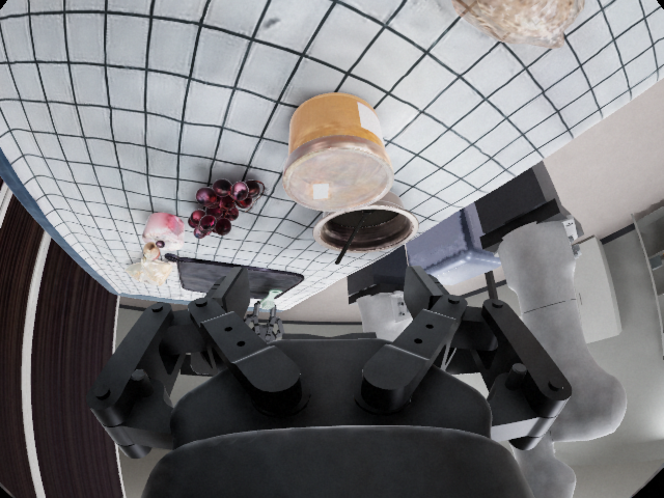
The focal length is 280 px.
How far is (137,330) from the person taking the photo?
0.081 meters

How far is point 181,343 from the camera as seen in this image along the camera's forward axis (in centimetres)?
9.8

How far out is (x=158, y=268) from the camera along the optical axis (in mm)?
507

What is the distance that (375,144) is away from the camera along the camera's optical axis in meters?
0.183

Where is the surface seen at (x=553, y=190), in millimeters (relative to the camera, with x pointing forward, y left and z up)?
(433, -442, 117)

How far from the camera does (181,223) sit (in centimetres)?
37.0

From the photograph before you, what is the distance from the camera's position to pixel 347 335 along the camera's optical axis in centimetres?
8.9

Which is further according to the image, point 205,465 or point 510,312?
point 510,312

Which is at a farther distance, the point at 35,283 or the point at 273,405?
the point at 35,283

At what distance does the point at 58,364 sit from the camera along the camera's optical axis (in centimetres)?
68.6

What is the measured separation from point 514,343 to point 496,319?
0.016 meters

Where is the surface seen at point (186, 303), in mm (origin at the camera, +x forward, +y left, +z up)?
(949, 547, -205)

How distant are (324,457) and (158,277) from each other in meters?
0.621

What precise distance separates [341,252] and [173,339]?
31.2cm

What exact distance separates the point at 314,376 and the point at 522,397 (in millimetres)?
62

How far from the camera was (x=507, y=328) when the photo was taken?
0.276 feet

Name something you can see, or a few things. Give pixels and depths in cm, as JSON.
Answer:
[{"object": "plastic jar", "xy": [338, 120], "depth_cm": 18.6}, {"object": "pink cake", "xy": [161, 224], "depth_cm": 34.1}]

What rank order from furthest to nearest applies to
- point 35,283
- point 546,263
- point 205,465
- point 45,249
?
point 45,249 > point 35,283 > point 546,263 > point 205,465
